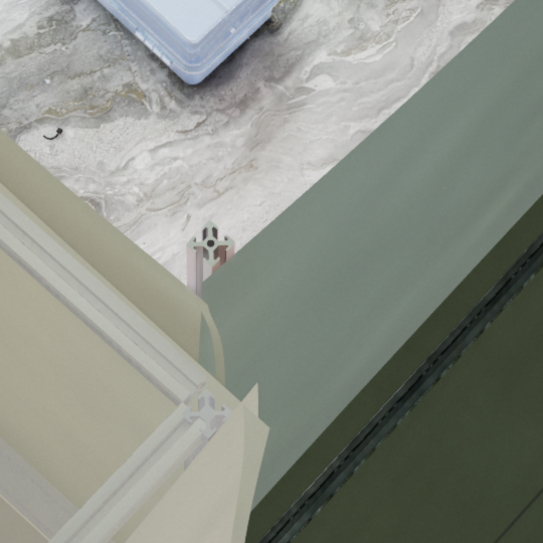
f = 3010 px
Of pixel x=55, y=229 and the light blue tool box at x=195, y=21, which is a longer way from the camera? The light blue tool box at x=195, y=21.
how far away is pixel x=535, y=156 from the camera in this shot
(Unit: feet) Around 11.1 ft.
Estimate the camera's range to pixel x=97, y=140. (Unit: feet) Around 11.6 ft.
